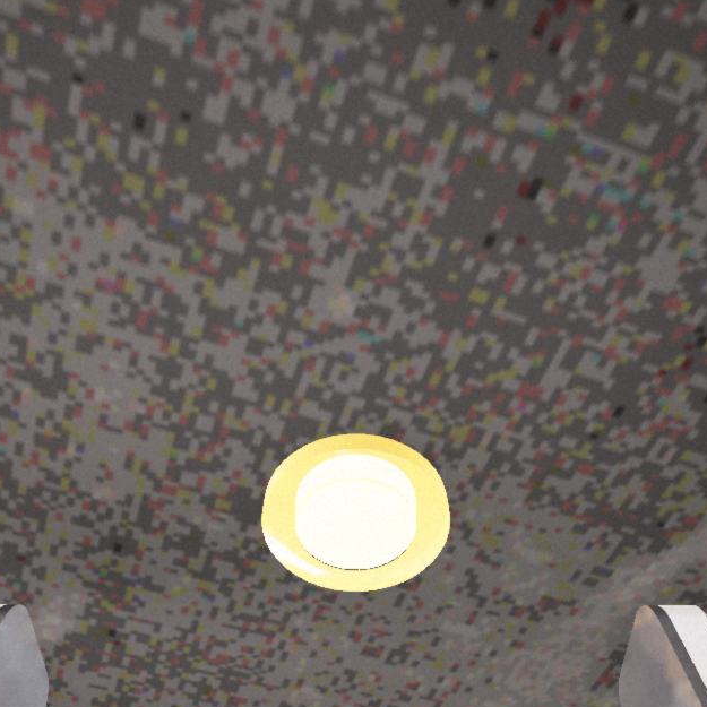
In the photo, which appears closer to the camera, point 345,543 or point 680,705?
point 680,705

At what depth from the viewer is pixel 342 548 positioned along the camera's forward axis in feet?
0.333

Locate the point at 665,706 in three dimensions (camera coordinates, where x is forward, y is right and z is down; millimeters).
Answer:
(85, 40, 45)

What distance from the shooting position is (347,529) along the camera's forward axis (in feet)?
0.327

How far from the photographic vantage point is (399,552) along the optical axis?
0.102 metres

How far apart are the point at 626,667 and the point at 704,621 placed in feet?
0.053

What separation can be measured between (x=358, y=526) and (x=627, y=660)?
43 millimetres

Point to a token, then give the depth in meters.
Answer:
[354, 508], 0.098 meters

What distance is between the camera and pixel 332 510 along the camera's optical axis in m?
0.098

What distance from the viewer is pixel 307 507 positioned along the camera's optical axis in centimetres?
9.8

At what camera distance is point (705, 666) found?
8.0cm

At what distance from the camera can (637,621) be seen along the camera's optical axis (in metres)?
0.093

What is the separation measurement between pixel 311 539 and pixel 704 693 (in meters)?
0.054

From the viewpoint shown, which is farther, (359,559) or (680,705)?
(359,559)

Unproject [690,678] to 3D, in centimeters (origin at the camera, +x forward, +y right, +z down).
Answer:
(7.9, 4.0, 3.9)

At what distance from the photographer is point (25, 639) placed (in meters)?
0.092
